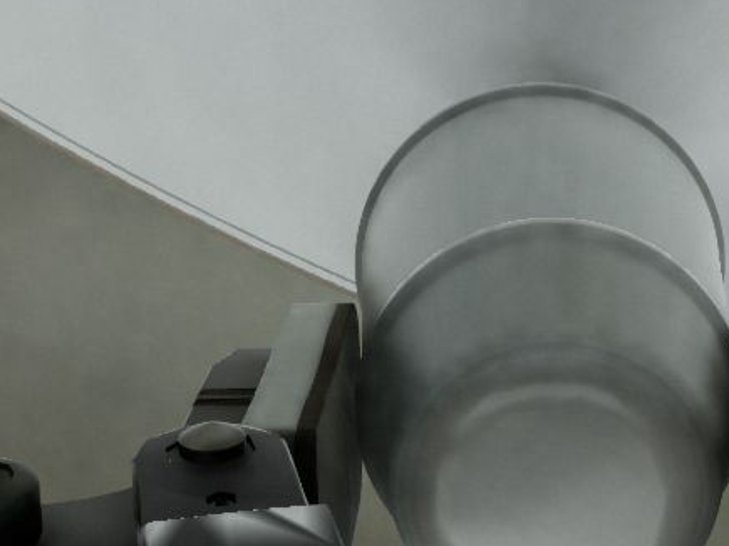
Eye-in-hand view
### Roughly how far is the grey container @ <476, 250> from pixel <39, 429> in the actual scene (cm)? Return JSON.
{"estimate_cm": 95.3}

### Estimate how far from the lens the grey container @ <476, 250> is. Measure in cm. Return JSON.
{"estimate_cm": 16.8}

### whats closer to the camera pixel <39, 429> or pixel <476, 464>
Return JSON.
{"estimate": "pixel <476, 464>"}

### Which one is more distant from the lens: pixel <421, 208> or pixel <491, 359>? Return JSON.
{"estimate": "pixel <421, 208>"}

### Depth estimate for pixel <662, 374>, please. Measure in cm. Return JSON.
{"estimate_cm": 15.3}

### Tell me the distance between the camera and pixel <93, 364>. Measure in cm. Return JSON.
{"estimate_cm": 107.9}

### Pixel <532, 151> is how far from the camera (cm)? Return JSON.
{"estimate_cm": 19.1}

### How far is pixel <421, 208> located from pixel <93, 364> (cm)? Return JSON.
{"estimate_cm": 90.6}

